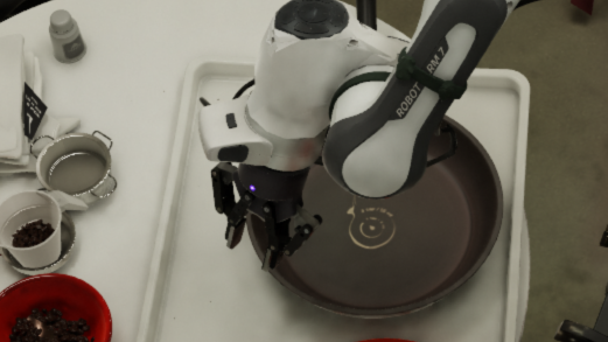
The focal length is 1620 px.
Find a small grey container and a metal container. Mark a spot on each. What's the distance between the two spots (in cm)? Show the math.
Small grey container: pixel (68, 47), depth ~ 217.6 cm
Metal container: pixel (58, 166), depth ~ 210.3 cm
Gap across the image ~ 16.4 cm
Depth gap = 217.6 - 210.3 = 7.3 cm
Total distance = sqrt(gap across the image**2 + depth gap**2) = sqrt(16.4**2 + 7.3**2) = 18.0 cm
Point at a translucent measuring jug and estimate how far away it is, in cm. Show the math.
Location: (27, 208)
Edge pixels: (13, 255), (51, 191)
Size in pixels = sqrt((51 - 13)**2 + (255 - 191)**2) = 74 px
Actual size ~ 9.2 cm
Distance from the camera = focal length * actual size / size in pixels = 1620 * 9.2 / 74 = 201.4 cm
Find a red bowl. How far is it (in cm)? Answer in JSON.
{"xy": [44, 291], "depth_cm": 197.7}
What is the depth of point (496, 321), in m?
1.931
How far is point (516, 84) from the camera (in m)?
2.077
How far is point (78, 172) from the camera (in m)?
2.095
